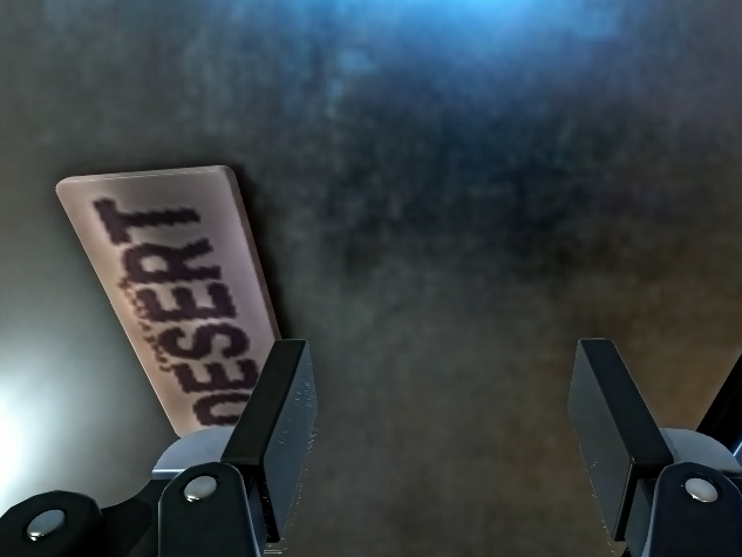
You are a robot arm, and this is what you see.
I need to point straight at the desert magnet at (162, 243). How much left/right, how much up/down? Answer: 2.8 inches left, 0.9 inches up
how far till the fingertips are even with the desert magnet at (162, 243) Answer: 0.7 inches
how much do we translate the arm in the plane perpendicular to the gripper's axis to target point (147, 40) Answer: 2.6 inches left, 2.7 inches up
